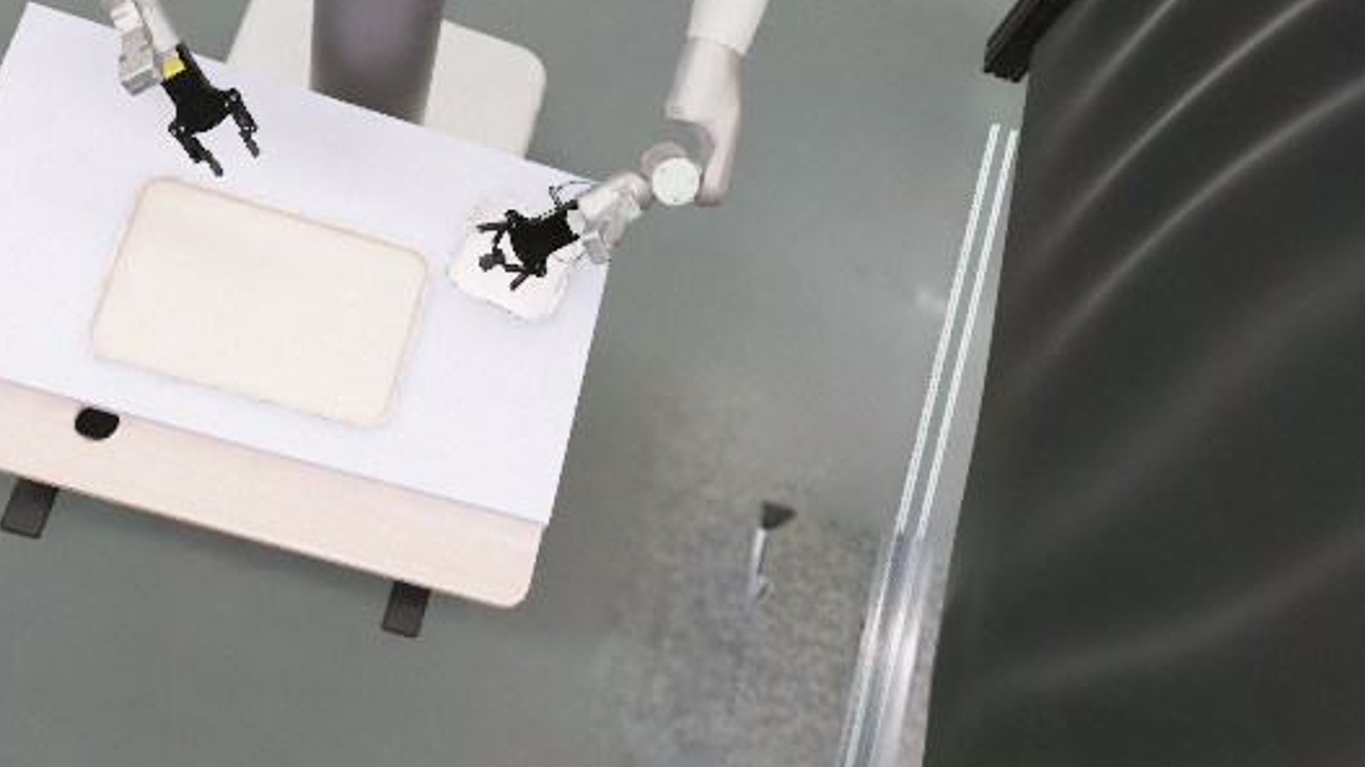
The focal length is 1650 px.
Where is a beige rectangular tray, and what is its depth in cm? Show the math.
Position in the image: (330, 330)
Edge pixels: (111, 258), (411, 346)
Size in pixels = sqrt((411 - 111)**2 + (346 - 258)**2) = 313 px
Real size ~ 37.6 cm
Depth = focal length * real size / size in pixels = 1650 * 37.6 / 313 = 198.2 cm
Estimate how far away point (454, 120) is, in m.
2.644
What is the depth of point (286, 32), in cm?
260.7
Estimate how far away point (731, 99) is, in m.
2.047
